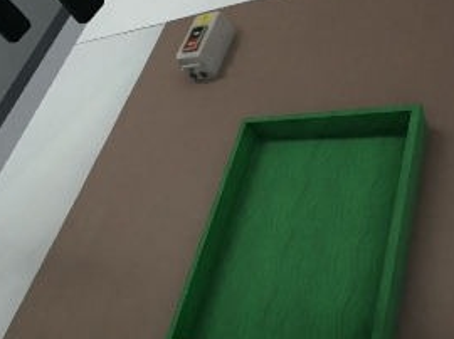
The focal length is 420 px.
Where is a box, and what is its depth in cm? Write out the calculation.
Position in the image: (308, 208)
Edges: (215, 197), (405, 264)
Apparent size = √((405 - 215)² + (264 - 197)²) = 201 px
True size ≈ 22.3 cm
Distance from the camera = focal length · true size / apparent size = 420 · 22.3 / 201 = 46.6 cm
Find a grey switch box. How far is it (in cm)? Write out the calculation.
Position in the image: (205, 57)
Edges: (190, 77), (221, 14)
Apparent size = √((221 - 190)² + (77 - 14)²) = 70 px
True size ≈ 11.5 cm
Distance from the camera = focal length · true size / apparent size = 420 · 11.5 / 70 = 69.0 cm
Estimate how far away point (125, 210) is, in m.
0.647
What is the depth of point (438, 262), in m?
0.379
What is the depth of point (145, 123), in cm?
73.6
